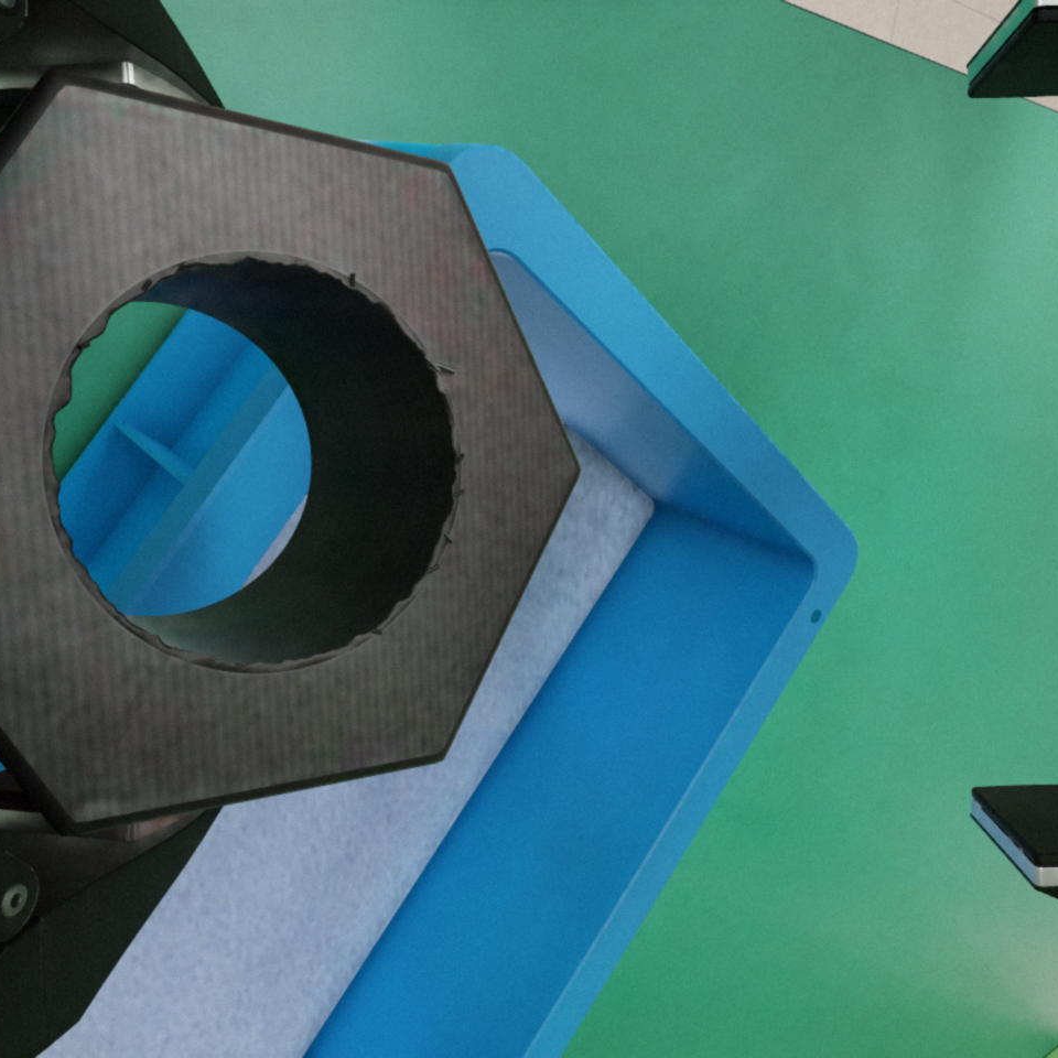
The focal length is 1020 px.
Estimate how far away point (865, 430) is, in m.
0.555
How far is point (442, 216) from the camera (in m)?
0.142
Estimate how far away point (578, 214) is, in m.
0.396
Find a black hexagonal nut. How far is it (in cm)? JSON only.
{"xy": [434, 573], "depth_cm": 14.4}
